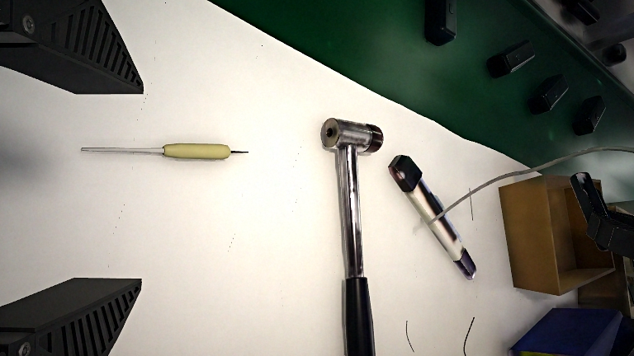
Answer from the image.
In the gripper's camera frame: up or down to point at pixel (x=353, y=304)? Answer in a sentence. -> Nudge it down.
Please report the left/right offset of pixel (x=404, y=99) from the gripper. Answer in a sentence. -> My estimate is 0.165 m right.
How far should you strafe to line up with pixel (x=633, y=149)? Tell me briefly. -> 0.285 m right, approximately.
